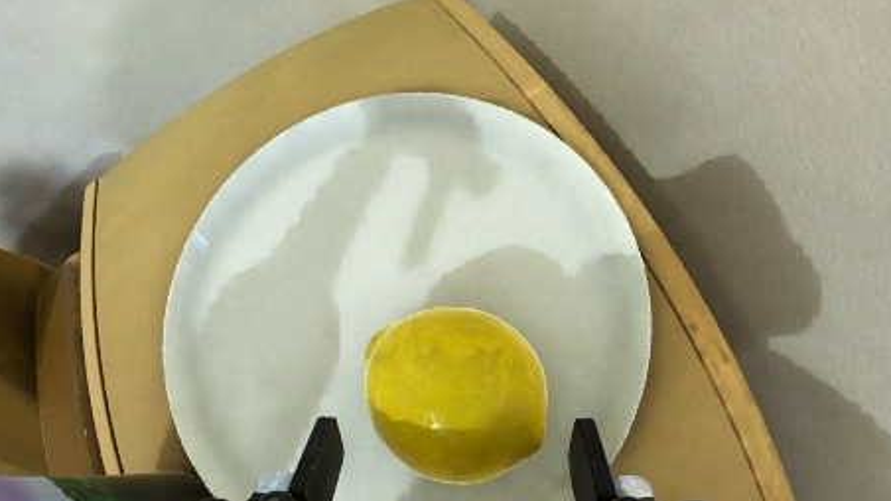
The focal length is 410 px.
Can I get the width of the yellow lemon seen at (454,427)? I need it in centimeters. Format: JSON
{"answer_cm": 6.4}
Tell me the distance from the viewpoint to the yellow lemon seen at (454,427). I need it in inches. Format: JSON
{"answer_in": 4.8}
